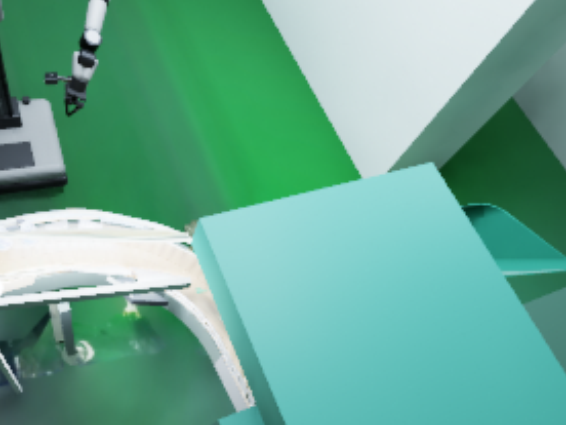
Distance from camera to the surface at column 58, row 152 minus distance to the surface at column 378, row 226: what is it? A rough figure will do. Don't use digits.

one hundred seven centimetres

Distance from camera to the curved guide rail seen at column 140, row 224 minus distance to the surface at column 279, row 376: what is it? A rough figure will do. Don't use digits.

sixty-four centimetres

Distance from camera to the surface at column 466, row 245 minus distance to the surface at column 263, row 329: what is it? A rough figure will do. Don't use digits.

thirty-three centimetres

